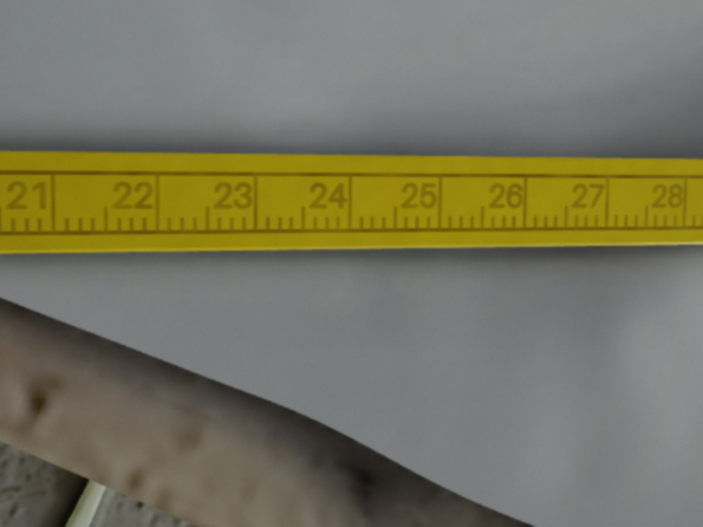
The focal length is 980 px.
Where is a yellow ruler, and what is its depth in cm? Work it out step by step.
Pixel: (679, 209)
Endpoints: (297, 155), (297, 249)
Apparent size = 249 - 155 = 94 px
Physical size ≈ 2.5 cm
Depth = focal length × physical size / apparent size = 980 × 2.5 / 94 = 26.1 cm
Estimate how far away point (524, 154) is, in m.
0.295
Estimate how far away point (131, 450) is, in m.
0.268
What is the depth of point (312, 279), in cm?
26.8
